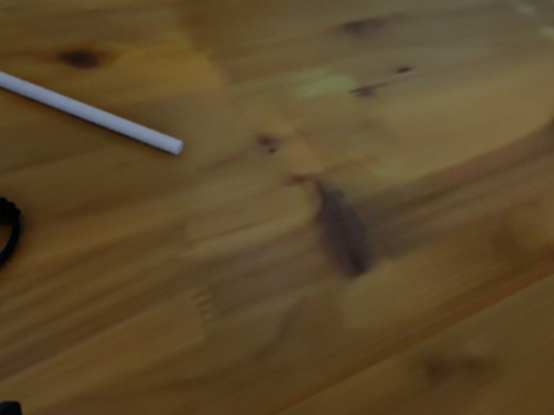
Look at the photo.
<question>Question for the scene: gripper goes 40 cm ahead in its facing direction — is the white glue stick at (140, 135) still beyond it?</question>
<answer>No.</answer>
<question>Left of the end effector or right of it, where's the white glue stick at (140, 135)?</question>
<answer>left</answer>
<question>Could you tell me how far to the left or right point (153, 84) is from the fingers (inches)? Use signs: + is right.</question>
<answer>-3.1</answer>
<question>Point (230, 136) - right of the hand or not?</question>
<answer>No.</answer>
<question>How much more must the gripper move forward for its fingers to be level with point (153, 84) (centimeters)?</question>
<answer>21.8</answer>
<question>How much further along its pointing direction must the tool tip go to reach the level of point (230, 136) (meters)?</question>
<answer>0.194</answer>
